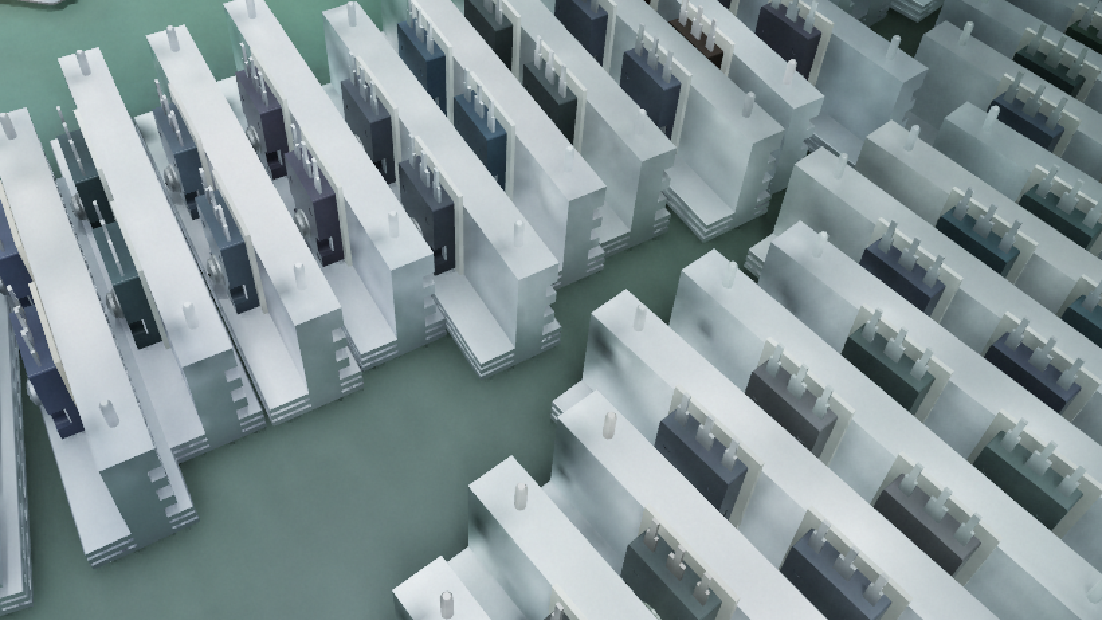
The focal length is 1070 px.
Prompt: How wide do my fingers need to spread to hold the heat sink bar at pixel (211, 404)?
Response: 0.7 inches

Prompt: how long is the heat sink bar at pixel (211, 404) actually, not in the image
Response: 3.0 inches

Prompt: How far back from the lens is the heat sink bar at pixel (211, 404)?
Response: 7.8 inches

